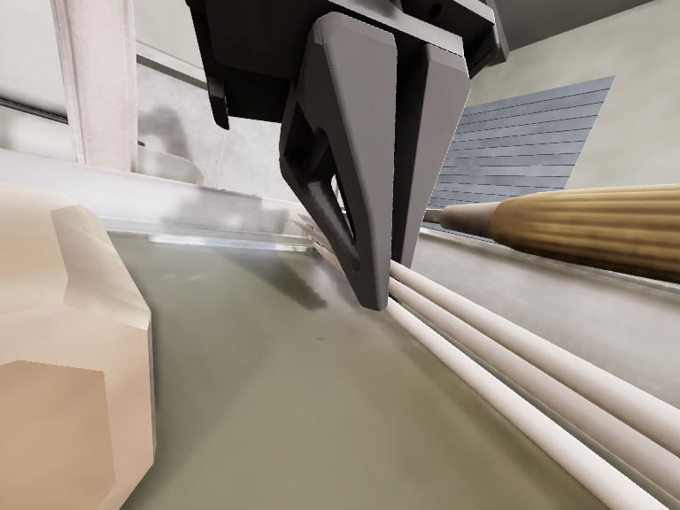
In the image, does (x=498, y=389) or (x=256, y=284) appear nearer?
(x=498, y=389)

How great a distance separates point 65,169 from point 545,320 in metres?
0.314

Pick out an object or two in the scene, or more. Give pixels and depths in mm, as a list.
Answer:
- wooden handled steel chisel [621,235]: 57 mm
- welding rod [490,387]: 42 mm

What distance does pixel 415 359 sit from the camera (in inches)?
3.28

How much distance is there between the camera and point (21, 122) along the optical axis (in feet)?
0.798

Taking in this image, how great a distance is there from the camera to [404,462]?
48 mm

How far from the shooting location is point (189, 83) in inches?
34.58

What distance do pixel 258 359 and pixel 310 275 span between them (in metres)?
0.087

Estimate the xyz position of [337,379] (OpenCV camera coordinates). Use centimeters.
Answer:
(-0.1, 4.2, 6.8)

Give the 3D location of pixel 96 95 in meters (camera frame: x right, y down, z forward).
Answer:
(-0.202, -0.132, 0.167)

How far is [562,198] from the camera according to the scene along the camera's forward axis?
0.070 metres

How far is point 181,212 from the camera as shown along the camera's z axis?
0.658 ft

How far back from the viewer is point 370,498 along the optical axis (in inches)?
1.61

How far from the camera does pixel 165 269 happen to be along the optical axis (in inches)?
4.78

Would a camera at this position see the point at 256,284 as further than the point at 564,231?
Yes

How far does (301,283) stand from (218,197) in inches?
5.80

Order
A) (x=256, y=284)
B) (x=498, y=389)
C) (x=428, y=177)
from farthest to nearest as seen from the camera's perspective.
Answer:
(x=256, y=284) → (x=428, y=177) → (x=498, y=389)

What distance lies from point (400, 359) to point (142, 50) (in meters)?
1.343
